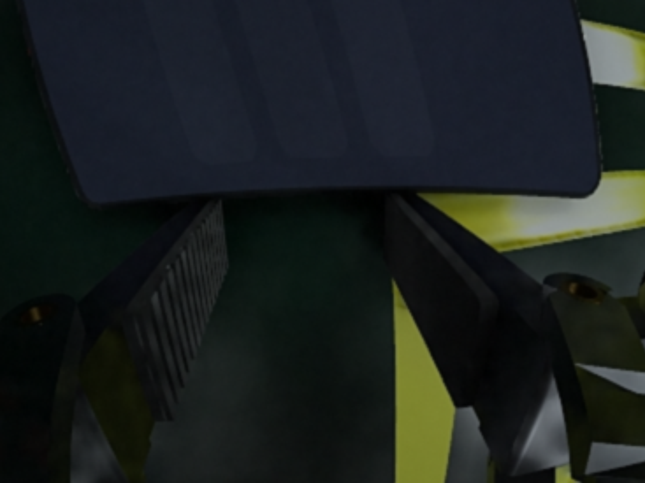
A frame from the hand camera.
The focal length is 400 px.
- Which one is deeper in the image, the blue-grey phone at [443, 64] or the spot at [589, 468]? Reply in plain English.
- Looks like the blue-grey phone at [443, 64].
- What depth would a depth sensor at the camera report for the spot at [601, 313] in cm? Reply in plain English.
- Approximately 3.5 cm.
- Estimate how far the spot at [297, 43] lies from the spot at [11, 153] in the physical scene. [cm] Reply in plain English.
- Straight line: 9.6 cm.
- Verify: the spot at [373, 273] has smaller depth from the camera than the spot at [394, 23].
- No.
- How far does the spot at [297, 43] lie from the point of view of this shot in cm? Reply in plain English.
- That's 8.7 cm.
